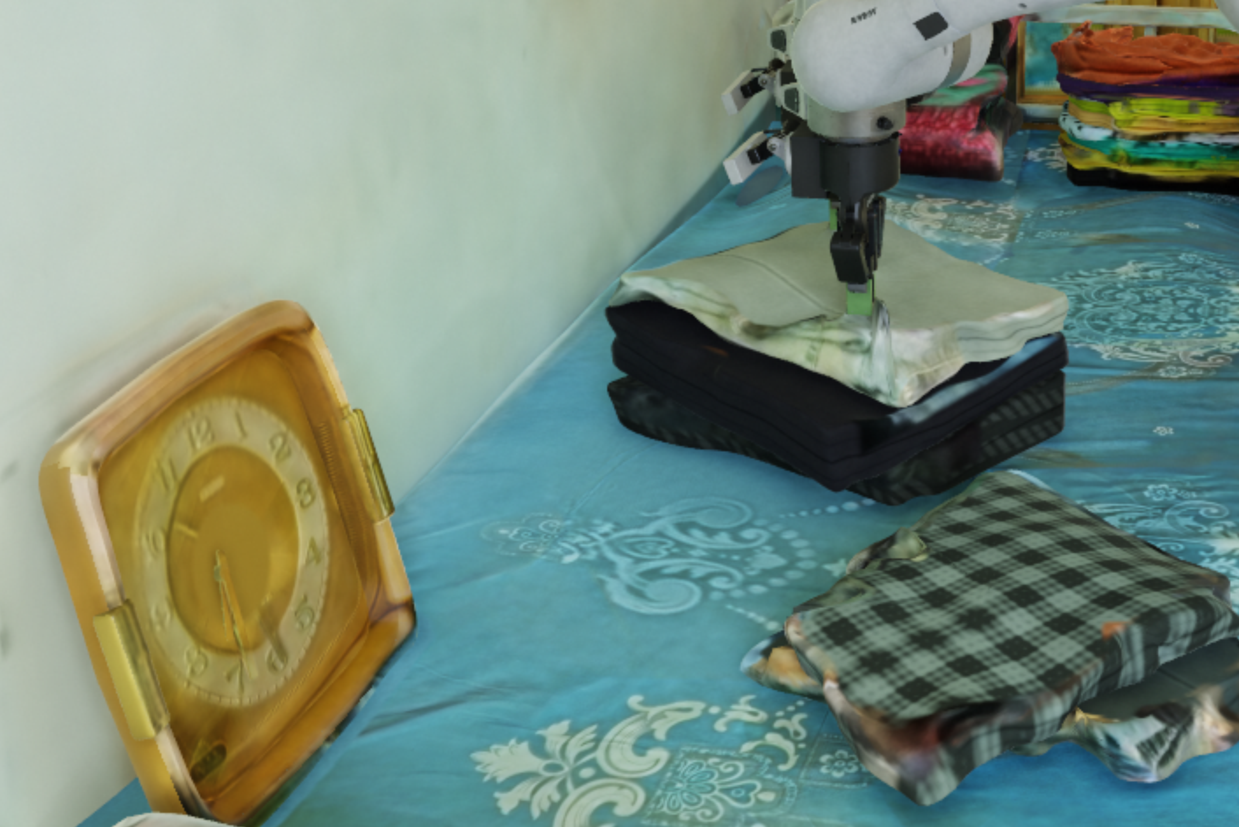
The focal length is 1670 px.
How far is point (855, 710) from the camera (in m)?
1.179
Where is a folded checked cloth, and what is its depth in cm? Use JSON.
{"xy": [1038, 611], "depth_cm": 126.7}
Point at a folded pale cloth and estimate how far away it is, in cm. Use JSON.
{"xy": [743, 294], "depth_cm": 163.2}
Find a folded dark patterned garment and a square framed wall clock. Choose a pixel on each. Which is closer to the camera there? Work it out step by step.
Folded dark patterned garment: at (1022, 427), depth ≈ 162.7 cm
Square framed wall clock: at (274, 490), depth ≈ 122.3 cm
Comparison: 122.3 < 162.7
Closer: square framed wall clock
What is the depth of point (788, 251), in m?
1.725
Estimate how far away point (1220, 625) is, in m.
1.258
